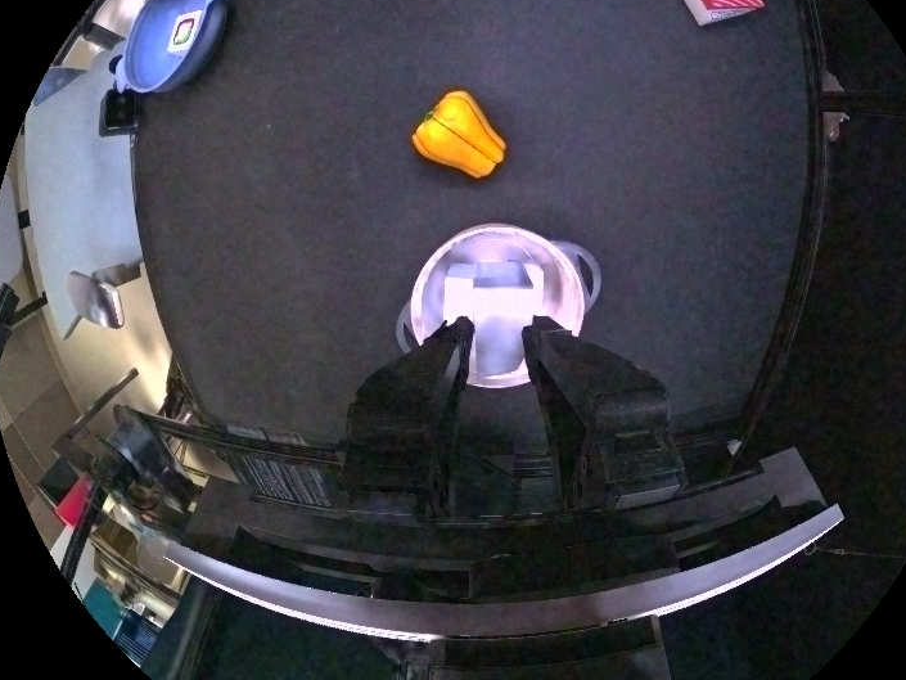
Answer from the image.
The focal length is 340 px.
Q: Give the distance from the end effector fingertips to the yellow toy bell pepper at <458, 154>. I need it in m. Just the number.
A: 0.120
